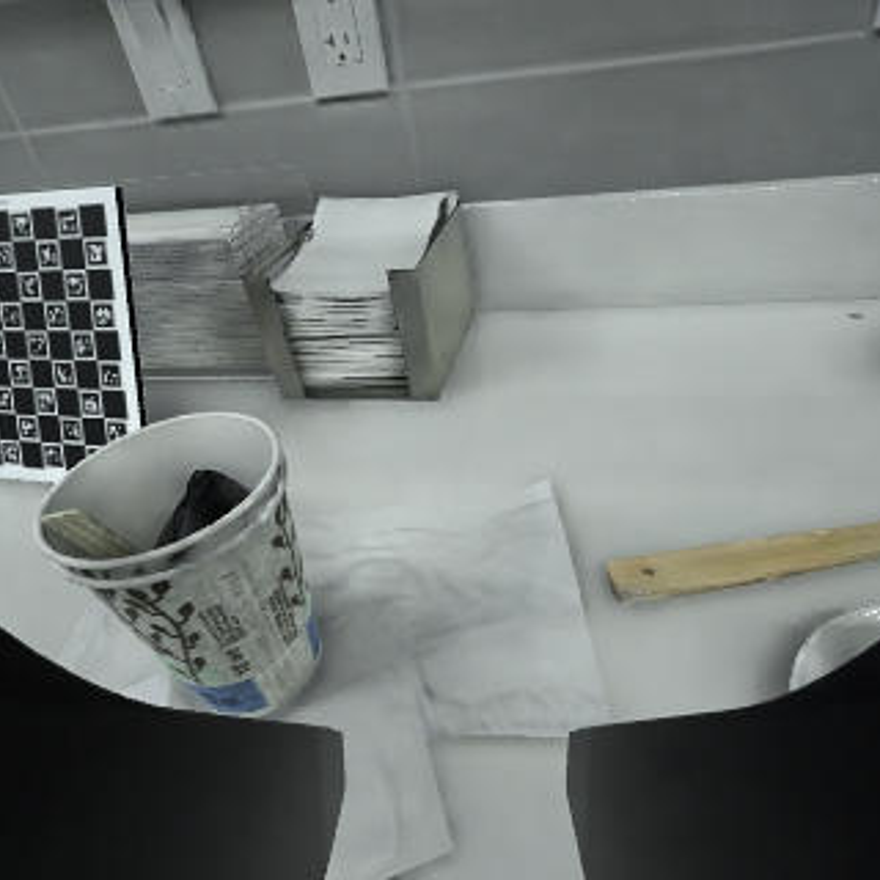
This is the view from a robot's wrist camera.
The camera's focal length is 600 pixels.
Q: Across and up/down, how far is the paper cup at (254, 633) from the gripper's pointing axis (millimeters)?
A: It's 82 millimeters left and 61 millimeters down in the gripper's frame.
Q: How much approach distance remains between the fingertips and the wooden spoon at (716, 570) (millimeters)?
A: The wooden spoon at (716, 570) is 195 millimeters ahead.
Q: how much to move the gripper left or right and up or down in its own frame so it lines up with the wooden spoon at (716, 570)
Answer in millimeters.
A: The alignment correction needed for the wooden spoon at (716, 570) in gripper coordinates is 132 millimeters right and 67 millimeters down.
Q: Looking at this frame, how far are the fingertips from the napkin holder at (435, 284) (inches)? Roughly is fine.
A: Something like 16 inches.
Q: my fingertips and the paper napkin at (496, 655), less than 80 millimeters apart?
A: No
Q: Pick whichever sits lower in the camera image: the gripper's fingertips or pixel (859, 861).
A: Pixel (859, 861) is lower in the camera image.
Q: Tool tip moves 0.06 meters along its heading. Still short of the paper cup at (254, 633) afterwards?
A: Yes
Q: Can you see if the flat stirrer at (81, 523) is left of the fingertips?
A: Yes
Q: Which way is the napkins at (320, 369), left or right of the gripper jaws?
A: That's left.
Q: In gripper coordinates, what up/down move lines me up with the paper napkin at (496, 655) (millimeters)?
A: In the gripper's frame, the vertical correction needed to align with the paper napkin at (496, 655) is 99 millimeters down.
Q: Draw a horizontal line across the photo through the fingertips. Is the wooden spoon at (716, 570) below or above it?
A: The wooden spoon at (716, 570) appears above the fingertips in the photo.
